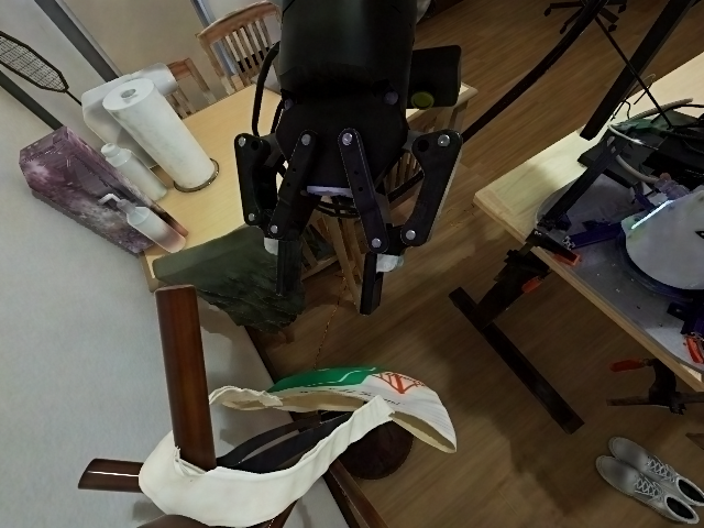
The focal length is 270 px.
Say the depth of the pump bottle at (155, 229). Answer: 718 millimeters
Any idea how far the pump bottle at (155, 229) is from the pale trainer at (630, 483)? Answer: 1746 millimeters
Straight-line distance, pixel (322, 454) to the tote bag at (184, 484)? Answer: 103 millimeters
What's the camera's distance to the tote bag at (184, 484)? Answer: 138 millimeters
